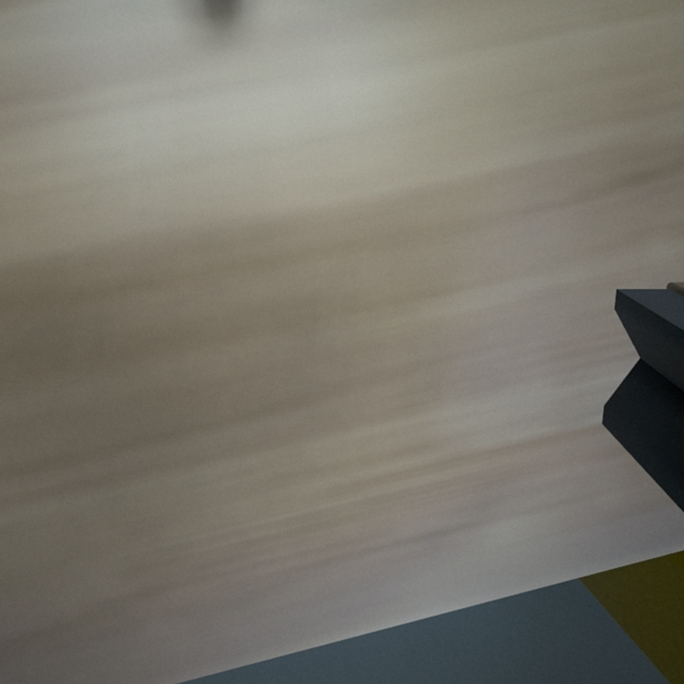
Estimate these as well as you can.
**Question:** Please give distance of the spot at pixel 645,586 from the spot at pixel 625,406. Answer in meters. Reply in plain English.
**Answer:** The distance from the spot at pixel 645,586 to the spot at pixel 625,406 is 0.677m.

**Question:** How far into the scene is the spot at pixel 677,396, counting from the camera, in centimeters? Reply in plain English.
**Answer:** The distance from the camera to the spot at pixel 677,396 is 10.4cm.

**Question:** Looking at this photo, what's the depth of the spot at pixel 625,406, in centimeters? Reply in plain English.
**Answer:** The range from the camera to the spot at pixel 625,406 is 11.4cm.

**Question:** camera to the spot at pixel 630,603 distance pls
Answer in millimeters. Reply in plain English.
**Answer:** The camera is separated from the spot at pixel 630,603 by 756mm.

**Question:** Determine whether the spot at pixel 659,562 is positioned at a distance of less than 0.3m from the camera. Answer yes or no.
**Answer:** no

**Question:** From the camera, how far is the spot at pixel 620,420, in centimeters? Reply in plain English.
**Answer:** The depth of the spot at pixel 620,420 is 11.3cm.

